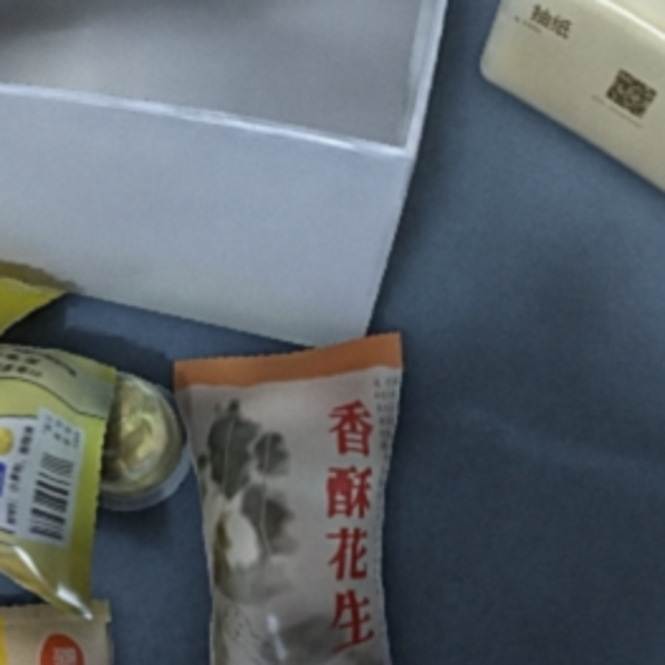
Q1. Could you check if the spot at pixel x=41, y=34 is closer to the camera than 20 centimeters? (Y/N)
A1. N.

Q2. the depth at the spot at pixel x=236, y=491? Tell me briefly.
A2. From the lens, the spot at pixel x=236, y=491 is about 21.3 centimeters away.

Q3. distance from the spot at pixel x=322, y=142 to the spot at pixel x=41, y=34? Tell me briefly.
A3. Straight-line distance, the spot at pixel x=322, y=142 to the spot at pixel x=41, y=34: 23.8 centimeters.

